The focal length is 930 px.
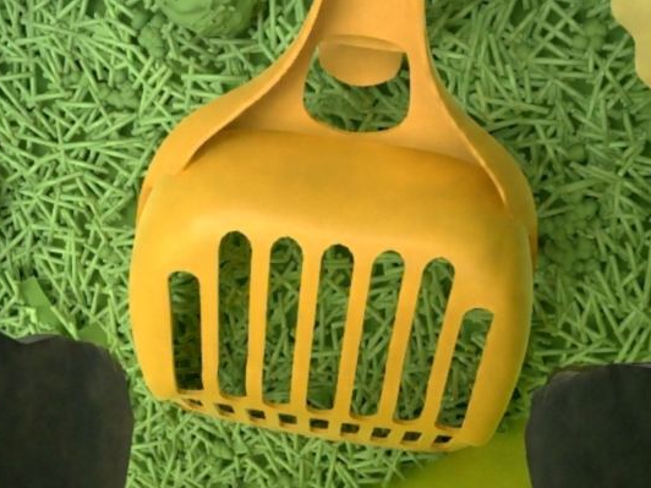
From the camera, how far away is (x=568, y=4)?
8.77 inches

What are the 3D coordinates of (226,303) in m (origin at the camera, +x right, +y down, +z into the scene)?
(-0.027, 0.017, 0.259)

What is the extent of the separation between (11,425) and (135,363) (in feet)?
0.692

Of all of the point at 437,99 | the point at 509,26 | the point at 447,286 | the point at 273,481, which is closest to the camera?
the point at 437,99

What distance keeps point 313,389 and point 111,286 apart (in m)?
0.064

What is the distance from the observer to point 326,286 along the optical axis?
0.839 feet

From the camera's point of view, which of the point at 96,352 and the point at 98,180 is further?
the point at 98,180

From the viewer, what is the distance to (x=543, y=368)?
0.824 ft

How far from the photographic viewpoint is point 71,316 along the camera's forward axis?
0.891ft

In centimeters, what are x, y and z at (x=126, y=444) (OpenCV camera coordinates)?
(-2.0, 2.1, 9.6)

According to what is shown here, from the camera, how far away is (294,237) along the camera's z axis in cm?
19.6

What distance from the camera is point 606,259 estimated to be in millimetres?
237

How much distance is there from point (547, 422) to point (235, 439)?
0.644 ft

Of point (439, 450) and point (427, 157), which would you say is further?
point (439, 450)

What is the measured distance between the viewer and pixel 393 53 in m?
0.214

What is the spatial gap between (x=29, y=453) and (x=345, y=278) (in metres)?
0.192

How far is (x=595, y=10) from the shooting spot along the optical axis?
0.218m

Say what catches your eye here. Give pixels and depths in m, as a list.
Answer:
- litter scoop (294, 181): 0.199 m
